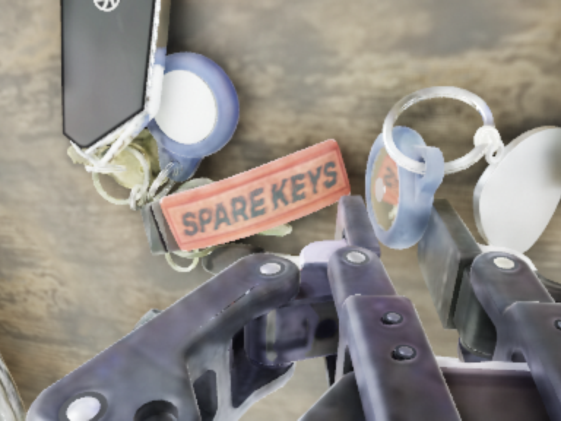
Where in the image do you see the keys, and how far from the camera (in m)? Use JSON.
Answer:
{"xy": [121, 103], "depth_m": 0.188}

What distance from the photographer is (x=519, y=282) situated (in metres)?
0.110

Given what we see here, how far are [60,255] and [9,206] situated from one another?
3.2cm

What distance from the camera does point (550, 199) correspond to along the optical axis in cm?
16.6

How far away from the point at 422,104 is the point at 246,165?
68 millimetres

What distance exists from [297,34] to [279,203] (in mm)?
56

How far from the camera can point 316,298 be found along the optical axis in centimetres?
11.3

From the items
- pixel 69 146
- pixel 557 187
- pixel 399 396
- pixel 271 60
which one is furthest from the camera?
pixel 69 146

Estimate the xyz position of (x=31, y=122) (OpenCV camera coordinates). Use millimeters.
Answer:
(-104, -37, 230)

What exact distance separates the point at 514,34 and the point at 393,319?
0.111 metres

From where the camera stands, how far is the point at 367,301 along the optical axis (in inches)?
3.69

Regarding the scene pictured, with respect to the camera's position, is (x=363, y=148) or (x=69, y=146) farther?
(x=69, y=146)

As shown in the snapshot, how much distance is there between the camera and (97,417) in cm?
7.3

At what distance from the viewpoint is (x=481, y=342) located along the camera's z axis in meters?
0.121

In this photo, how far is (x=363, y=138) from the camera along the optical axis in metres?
0.185

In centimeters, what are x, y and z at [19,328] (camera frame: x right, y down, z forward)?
(-13.2, 6.0, 27.9)

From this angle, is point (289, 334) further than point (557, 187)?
No

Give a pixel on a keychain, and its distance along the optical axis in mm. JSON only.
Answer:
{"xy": [512, 212], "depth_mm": 158}

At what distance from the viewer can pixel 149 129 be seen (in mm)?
204
